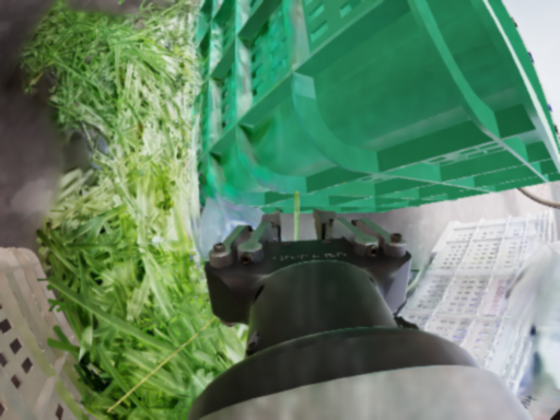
1. need distance the white plastic crate seen at (x=523, y=232) to the spot at pixel (x=326, y=334)
698 millimetres
2. How far is the spot at pixel (x=326, y=334) from where the picture was taken?
44 millimetres
3. How far is the spot at pixel (x=238, y=43) from the spot at pixel (x=224, y=2)?
113 millimetres
4. how far away is the white plastic crate seen at (x=523, y=232) from the camera in this shot
483 millimetres
